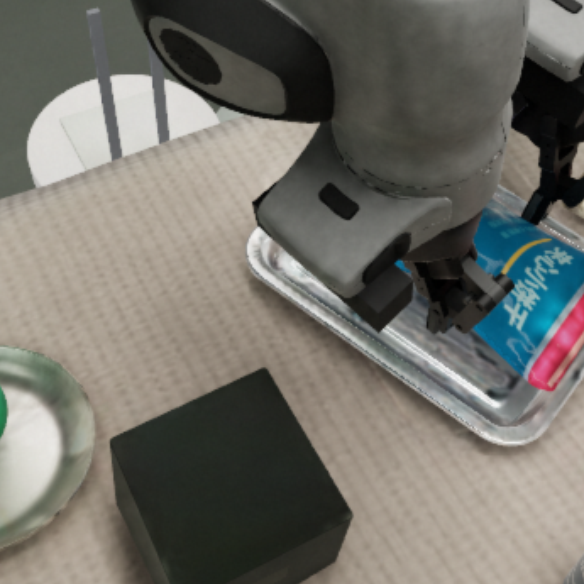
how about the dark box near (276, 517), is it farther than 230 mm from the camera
yes
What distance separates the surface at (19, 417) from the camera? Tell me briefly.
683 mm or so.
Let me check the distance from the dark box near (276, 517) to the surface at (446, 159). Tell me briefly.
225 mm
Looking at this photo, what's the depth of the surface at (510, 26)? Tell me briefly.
About 386 mm from the camera.
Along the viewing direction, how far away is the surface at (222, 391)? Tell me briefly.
Estimated at 603 mm.
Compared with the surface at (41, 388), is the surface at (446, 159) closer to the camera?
yes
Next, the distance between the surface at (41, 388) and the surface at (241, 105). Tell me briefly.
Estimated: 309 mm.
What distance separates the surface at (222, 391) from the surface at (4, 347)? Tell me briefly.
Roughly 173 mm in a straight line.
